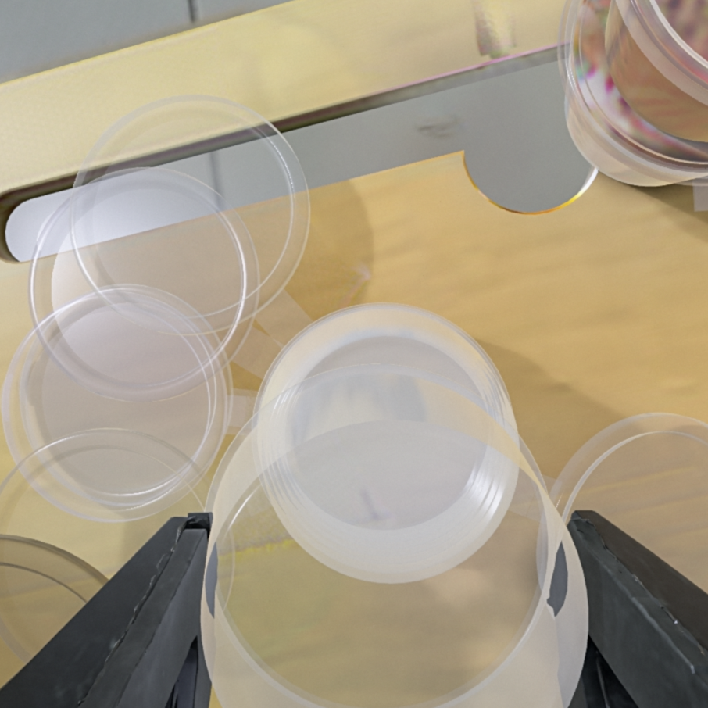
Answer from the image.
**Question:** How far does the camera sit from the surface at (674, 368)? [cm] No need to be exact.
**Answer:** Estimated at 16 centimeters.

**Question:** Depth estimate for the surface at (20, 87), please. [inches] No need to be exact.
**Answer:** 7 inches from the camera.

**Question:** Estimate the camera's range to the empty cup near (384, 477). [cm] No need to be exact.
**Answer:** It's about 7 centimeters away.

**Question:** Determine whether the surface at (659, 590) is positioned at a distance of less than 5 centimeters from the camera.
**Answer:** No.

